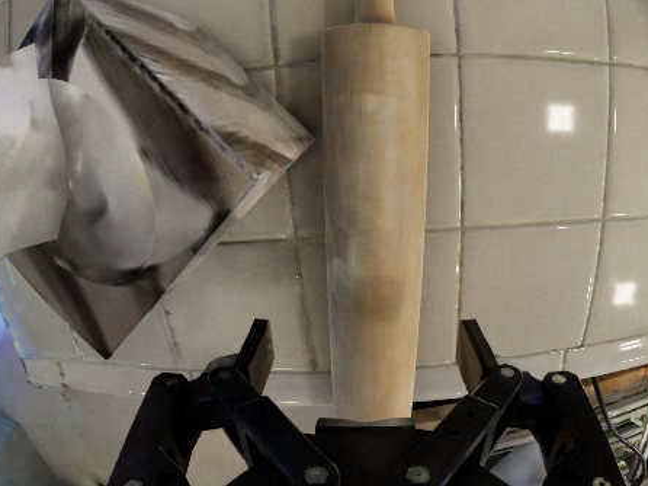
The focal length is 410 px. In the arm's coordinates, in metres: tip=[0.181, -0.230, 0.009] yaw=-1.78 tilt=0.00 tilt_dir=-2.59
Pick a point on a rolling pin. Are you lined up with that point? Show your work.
Rolling pin: at (375, 285)
Going straight down, the gripper lands at: (364, 294)
Gap right in the image ≈ 0.006 m
Gap up in the image ≈ 0.005 m
Image right, in the arm's axes = (cos(yaw), sin(yaw)) = (cos(-1.78), sin(-1.78)) = (-0.208, -0.978)
Image up, in the arm's axes = (-sin(yaw), cos(yaw)) = (0.978, -0.208)
Move = gap right × image right + gap up × image up = 0.006 × (-0.208, -0.978) + 0.005 × (0.978, -0.208) = (0.004, -0.007) m
New position = tip + move = (0.181, -0.230) + (0.004, -0.007) = (0.185, -0.237) m
Distance to move = √(0.004² + (-0.007)²) = 0.008 m
Lined up (within 0.02 m)? 0.008 < 0.02, so yes
